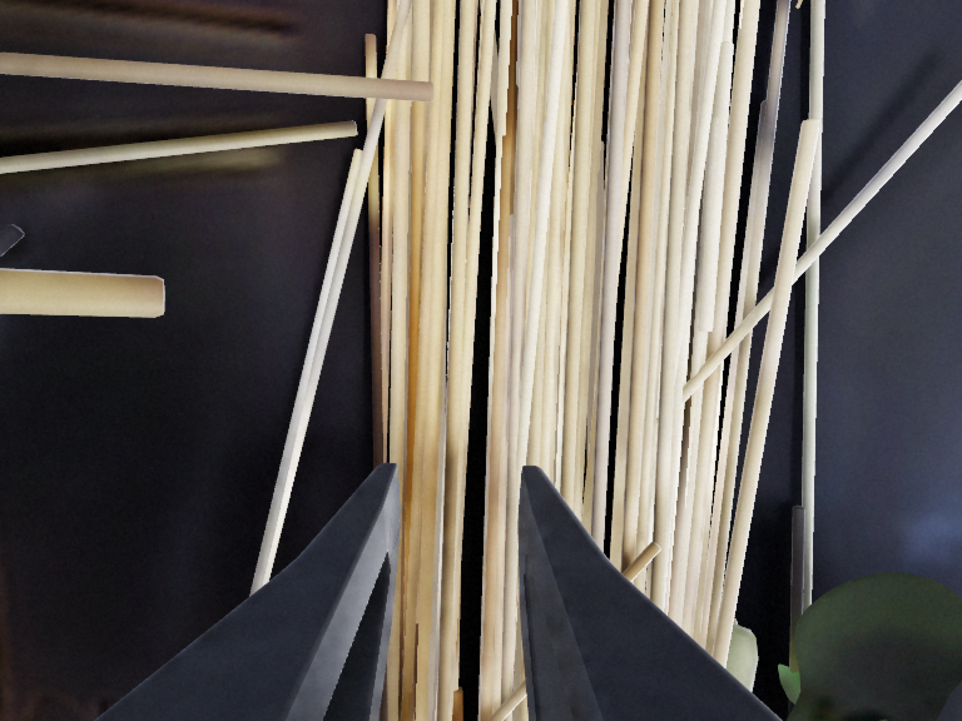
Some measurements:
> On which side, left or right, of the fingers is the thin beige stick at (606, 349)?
Right
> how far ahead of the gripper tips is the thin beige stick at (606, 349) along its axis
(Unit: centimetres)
2 centimetres
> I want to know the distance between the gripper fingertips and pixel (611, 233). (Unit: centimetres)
5 centimetres
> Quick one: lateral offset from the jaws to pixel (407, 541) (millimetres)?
11 millimetres to the left
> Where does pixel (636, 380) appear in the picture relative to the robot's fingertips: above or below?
Above
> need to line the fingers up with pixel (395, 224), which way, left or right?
Left
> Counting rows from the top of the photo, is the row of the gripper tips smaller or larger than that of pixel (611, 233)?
Larger
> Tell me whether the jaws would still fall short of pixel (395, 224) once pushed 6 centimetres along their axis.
No
